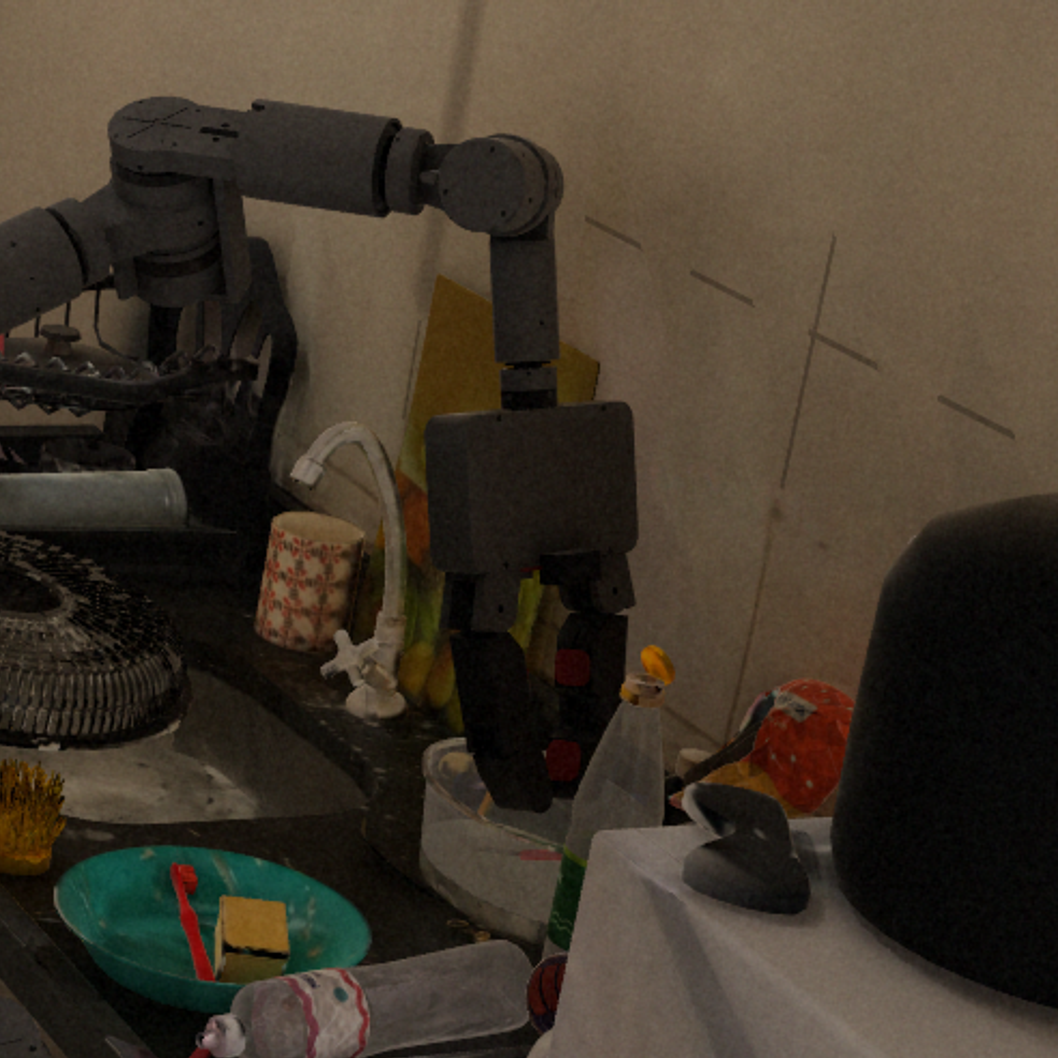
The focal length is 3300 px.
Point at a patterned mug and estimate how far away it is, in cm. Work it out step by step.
Pixel: (308, 553)
Endpoints: (264, 573), (356, 589)
Span in pixels = √((356 - 264)² + (589 - 573)²) = 93 px
Real span ≈ 8.2 cm
Depth = focal length × real span / span in pixels = 3300 × 8.2 / 93 = 291.0 cm
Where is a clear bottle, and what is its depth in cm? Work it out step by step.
Pixel: (267, 1011)
Endpoints: (376, 963), (391, 1049)
Span in pixels = √((391 - 376)² + (1049 - 963)²) = 87 px
Real span ≈ 5.8 cm
Depth = focal length × real span / span in pixels = 3300 × 5.8 / 87 = 220.0 cm
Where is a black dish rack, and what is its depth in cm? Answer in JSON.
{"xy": [196, 373], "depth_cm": 297.6}
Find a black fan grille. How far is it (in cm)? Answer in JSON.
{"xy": [22, 674], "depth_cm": 260.8}
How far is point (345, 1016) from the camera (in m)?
2.141
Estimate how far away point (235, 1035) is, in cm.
210.9
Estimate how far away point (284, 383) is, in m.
3.049
